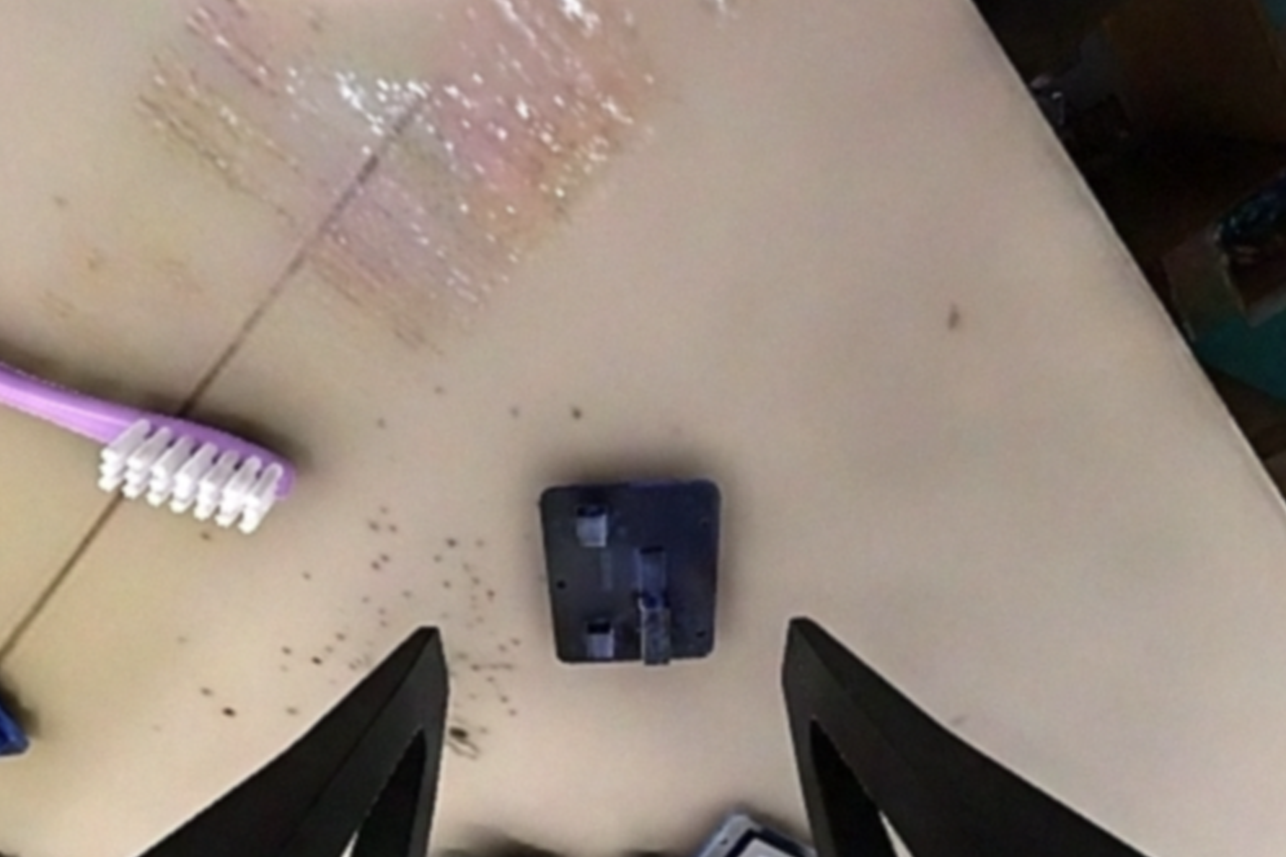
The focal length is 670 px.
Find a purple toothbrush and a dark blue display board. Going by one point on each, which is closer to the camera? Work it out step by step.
Purple toothbrush: pixel (179, 472), depth ≈ 10.4 cm
Dark blue display board: pixel (645, 596), depth ≈ 13.2 cm
Compare the depths: 10.4 < 13.2
Answer: purple toothbrush
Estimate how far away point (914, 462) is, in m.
0.125
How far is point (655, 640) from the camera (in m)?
0.134
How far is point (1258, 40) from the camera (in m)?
0.451
